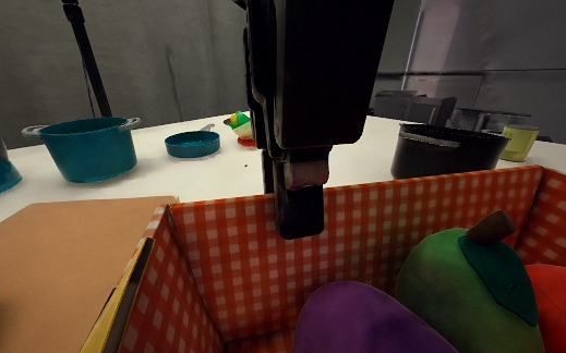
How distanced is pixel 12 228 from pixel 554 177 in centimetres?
46.4

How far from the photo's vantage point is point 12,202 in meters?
0.27

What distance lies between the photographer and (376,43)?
5.4 centimetres

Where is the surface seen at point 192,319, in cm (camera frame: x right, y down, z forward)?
(-4.4, 6.8, 10.3)

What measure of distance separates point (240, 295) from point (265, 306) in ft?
0.06

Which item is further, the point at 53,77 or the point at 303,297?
the point at 53,77

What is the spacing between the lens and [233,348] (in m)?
0.13

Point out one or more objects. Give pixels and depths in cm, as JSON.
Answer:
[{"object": "teal pot", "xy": [85, 144], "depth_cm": 28.4}, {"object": "teal frying pan", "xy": [188, 142], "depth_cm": 48.8}]

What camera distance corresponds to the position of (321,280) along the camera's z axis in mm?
140

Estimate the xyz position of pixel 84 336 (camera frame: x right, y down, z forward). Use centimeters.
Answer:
(-12.1, 9.6, 12.6)

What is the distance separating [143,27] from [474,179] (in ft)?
4.13

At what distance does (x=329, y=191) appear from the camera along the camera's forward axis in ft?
0.41

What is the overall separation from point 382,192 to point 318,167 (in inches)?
2.74

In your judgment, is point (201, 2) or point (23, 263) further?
point (201, 2)

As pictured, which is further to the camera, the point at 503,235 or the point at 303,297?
the point at 303,297

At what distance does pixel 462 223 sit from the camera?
0.15 meters

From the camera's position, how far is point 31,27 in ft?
2.10

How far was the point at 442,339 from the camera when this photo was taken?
0.290ft
